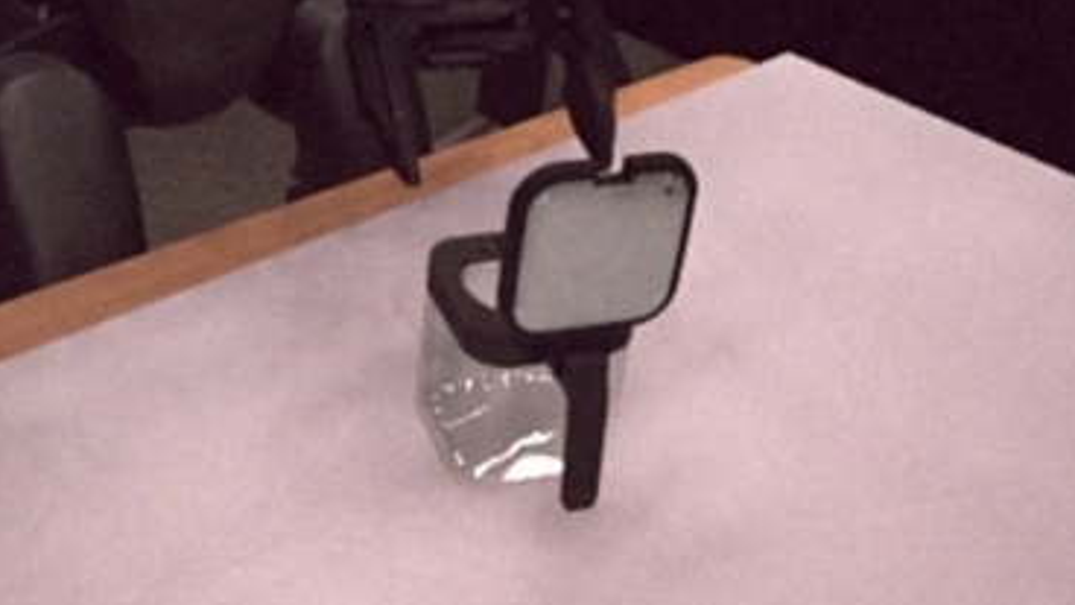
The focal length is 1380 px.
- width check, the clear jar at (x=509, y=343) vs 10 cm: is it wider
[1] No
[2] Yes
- [1]
